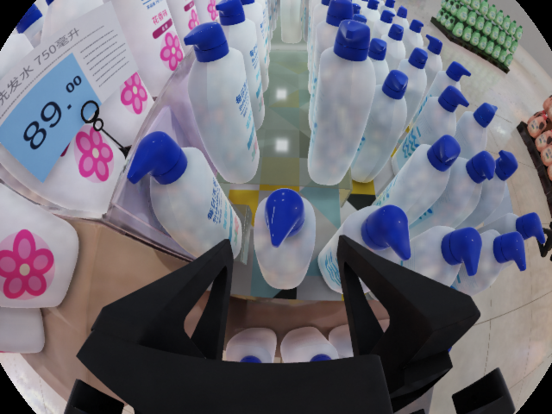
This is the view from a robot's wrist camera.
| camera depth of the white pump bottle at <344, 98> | 19.3 cm. |
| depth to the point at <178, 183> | 17.4 cm. |
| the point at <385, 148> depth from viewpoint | 31.8 cm. |
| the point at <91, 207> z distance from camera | 16.3 cm. |
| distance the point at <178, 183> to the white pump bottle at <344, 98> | 17.7 cm. |
